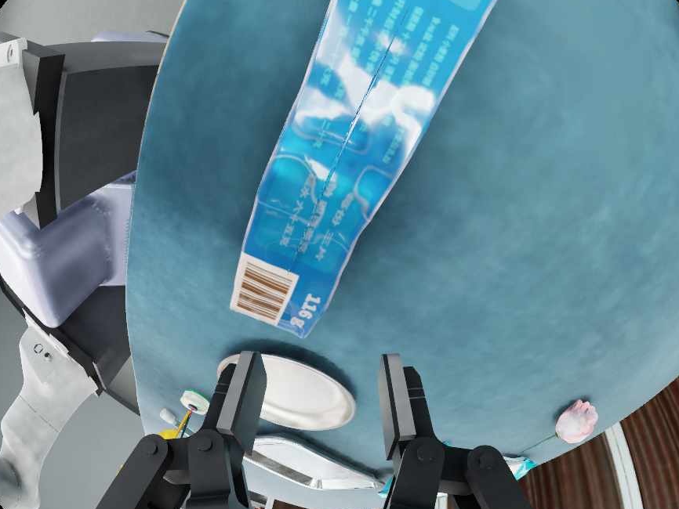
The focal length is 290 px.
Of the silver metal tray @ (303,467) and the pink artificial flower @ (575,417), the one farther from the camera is the silver metal tray.
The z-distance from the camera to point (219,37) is 11.2 cm.
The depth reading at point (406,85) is 7.7 cm.
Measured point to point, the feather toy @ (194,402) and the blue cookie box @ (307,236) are 31.4 cm apart.
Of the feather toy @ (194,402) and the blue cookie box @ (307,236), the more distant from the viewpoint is the feather toy.
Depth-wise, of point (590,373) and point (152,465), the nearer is point (152,465).
